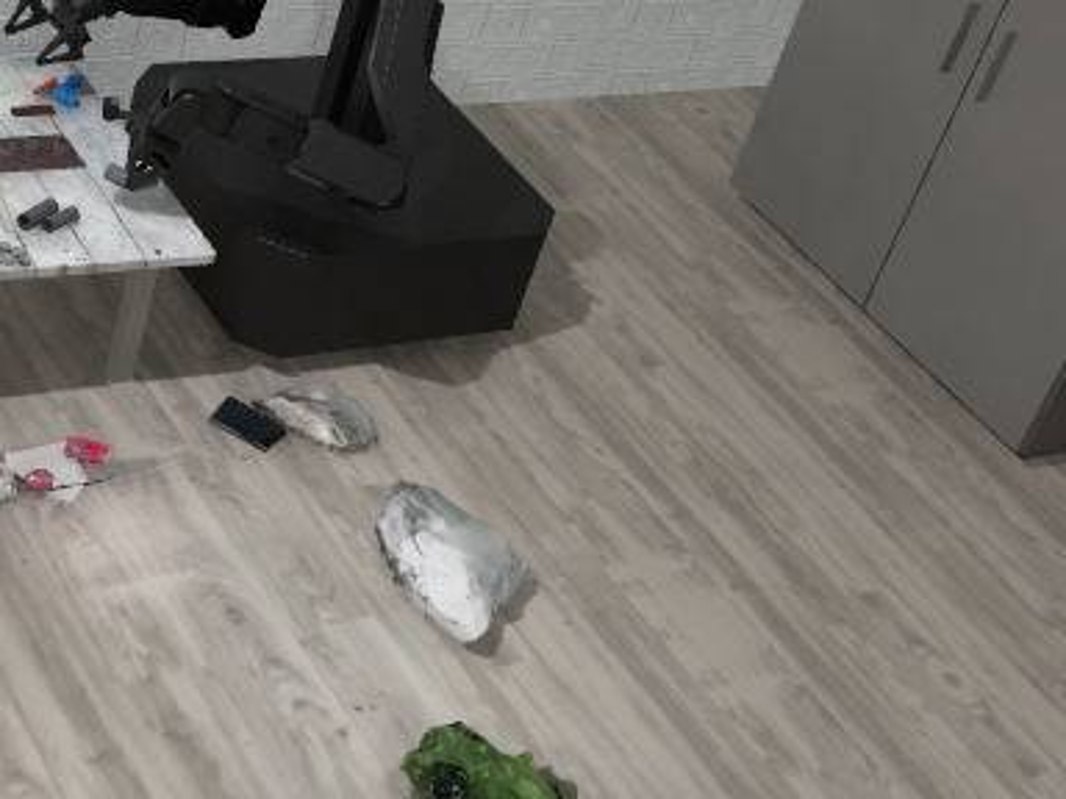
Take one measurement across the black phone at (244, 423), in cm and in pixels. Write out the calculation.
Actual size ~ 11.4 cm
Edges: (218, 408), (277, 443)
Size in the image = sqrt((277 - 218)**2 + (443 - 408)**2) = 69 px
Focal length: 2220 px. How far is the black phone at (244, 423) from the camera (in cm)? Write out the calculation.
Distance = focal length * actual size / size in the image = 2220 * 11.4 / 69 = 366.8 cm
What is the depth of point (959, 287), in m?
4.120
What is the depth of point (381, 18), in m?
3.421
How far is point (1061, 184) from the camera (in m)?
3.892
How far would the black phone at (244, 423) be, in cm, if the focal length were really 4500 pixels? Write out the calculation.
Distance = focal length * actual size / size in the image = 4500 * 11.4 / 69 = 743.5 cm
